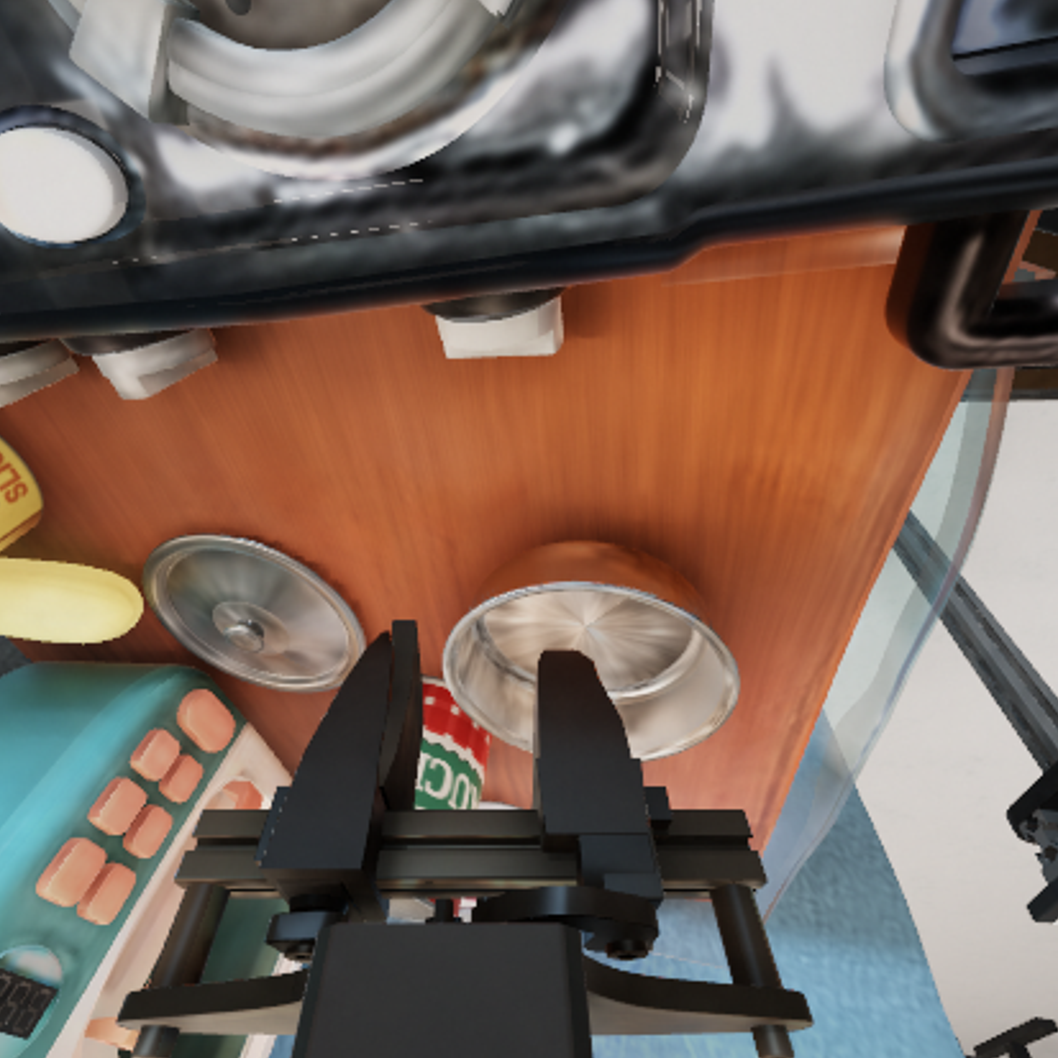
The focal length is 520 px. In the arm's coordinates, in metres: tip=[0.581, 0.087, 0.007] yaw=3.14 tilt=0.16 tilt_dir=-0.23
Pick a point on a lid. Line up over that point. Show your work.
Lid: at (195, 587)
Going straight down, the gripper lands at: (510, 512)
Offset right in the picture ≈ -0.133 m
Offset up in the picture ≈ -0.051 m
Picture right, in the arm's axes = (cos(yaw), sin(yaw)) = (cos(3.14), sin(3.14)) = (-1.000, 0.002)
Picture up, in the arm's axes = (-sin(yaw), cos(yaw)) = (-0.002, -1.000)
Move = offset right × picture right + offset up × picture up = -0.133 × (-1.000, 0.002) + (-0.051) × (-0.002, -1.000) = (0.133, 0.051) m
Target = tip + move = (0.581, 0.087) + (0.133, 0.051) = (0.714, 0.138) m
Distance to move = √(0.133² + 0.051²) = 0.142 m
Lined up before moving (within 0.02 m)? 0.142 ≥ 0.02, so no
